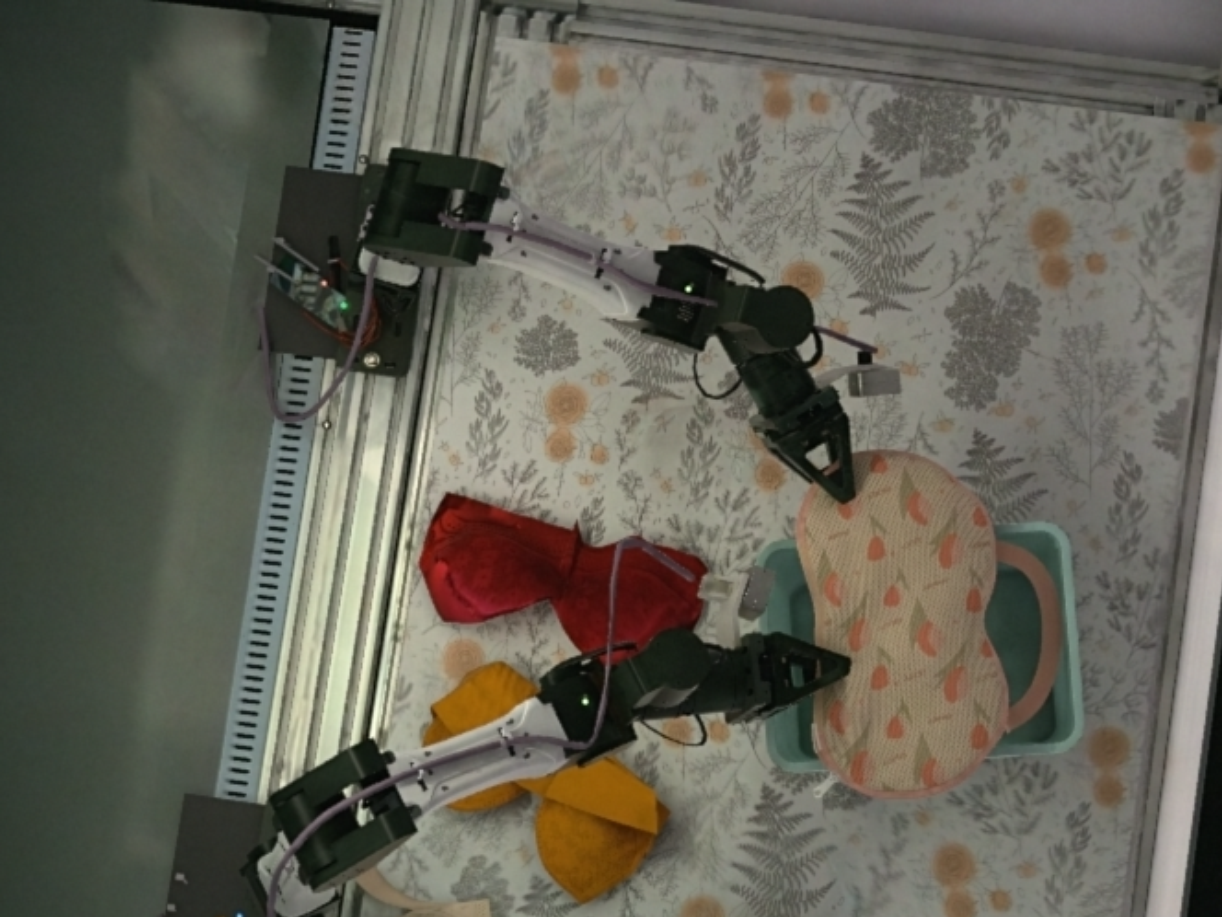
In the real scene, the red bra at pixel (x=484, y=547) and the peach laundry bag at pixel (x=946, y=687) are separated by 49cm, point to point.
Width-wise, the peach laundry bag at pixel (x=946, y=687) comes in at 23cm.
